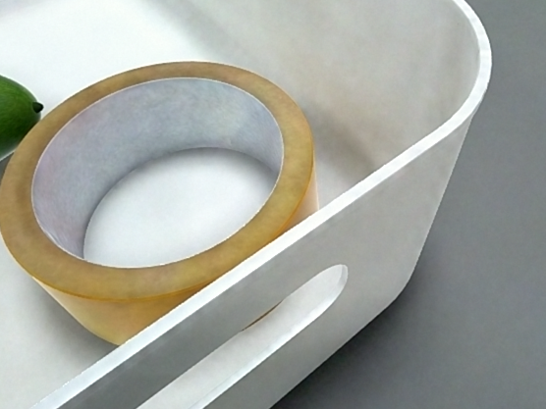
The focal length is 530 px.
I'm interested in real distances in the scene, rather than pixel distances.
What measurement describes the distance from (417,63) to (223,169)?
0.318ft

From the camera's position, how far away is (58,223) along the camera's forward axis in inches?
7.36

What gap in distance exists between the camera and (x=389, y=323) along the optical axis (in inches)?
6.95

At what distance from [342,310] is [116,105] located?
11.3 cm

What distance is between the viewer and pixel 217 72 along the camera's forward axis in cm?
19.5

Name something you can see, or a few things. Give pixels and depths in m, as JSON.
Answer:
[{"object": "yellow tape roll", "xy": [66, 147], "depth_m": 0.191}]

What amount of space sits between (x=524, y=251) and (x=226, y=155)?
12.4cm

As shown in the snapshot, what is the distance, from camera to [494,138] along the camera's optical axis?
21.5cm

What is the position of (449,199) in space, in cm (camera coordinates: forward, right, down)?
(20.1, 7.1, -0.2)

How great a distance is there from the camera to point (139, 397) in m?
0.098

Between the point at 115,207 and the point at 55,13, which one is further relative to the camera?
the point at 55,13

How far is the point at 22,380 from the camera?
0.594 feet

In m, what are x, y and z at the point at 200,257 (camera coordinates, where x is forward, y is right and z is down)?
(0.152, -0.018, 0.014)

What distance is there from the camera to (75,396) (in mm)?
82

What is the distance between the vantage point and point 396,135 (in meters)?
0.176

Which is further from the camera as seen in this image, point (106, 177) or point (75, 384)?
point (106, 177)

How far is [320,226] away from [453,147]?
1.54 inches
